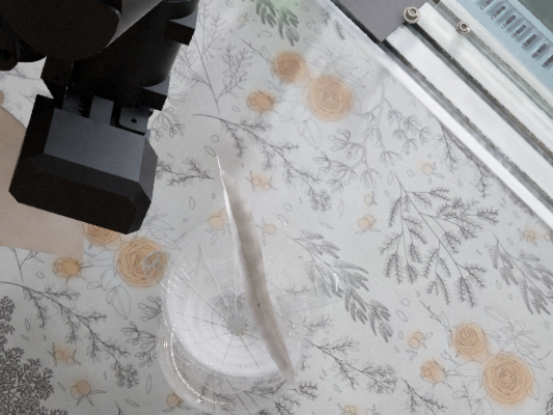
[request] Range to the spot at pixel (398, 246)?
[reply] 97.8 centimeters
[request] Say the depth of the spot at pixel (462, 392).
[reply] 94.8 centimeters
[request] Find the distance between the spot at pixel (241, 27) and the camera.
[reply] 102.1 centimeters
[request] please estimate depth for the spot at pixel (427, 89)
[reply] 103.2 centimeters
[request] Which of the two, the spot at pixel (479, 74) or the spot at pixel (66, 195), is further from the camera?
[reply] the spot at pixel (479, 74)
